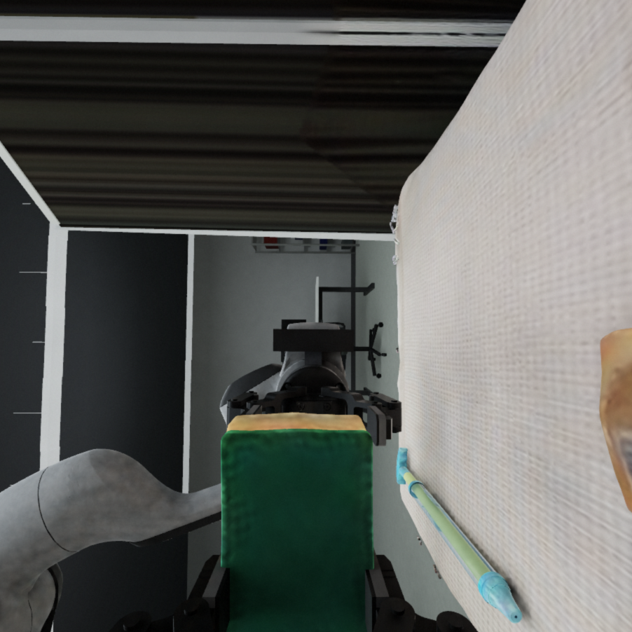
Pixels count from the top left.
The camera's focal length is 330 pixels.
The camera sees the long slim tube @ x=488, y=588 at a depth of 34.2 centimetres.
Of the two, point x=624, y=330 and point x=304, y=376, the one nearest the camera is point x=624, y=330.
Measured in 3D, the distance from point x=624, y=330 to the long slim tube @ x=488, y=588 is 31.3 centimetres.
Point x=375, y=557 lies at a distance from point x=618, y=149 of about 31.4 centimetres.
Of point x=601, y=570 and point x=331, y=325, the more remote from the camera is point x=331, y=325.
